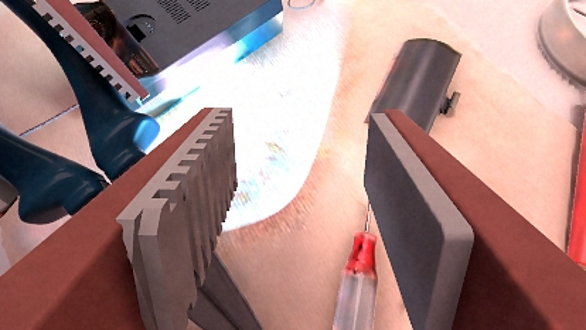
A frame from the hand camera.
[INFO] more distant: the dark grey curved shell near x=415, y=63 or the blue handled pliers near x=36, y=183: The dark grey curved shell.
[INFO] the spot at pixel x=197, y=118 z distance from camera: 6.4 cm.
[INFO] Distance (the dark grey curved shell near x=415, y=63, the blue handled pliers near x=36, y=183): 19.7 cm.
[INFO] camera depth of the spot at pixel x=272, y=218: 18.0 cm.
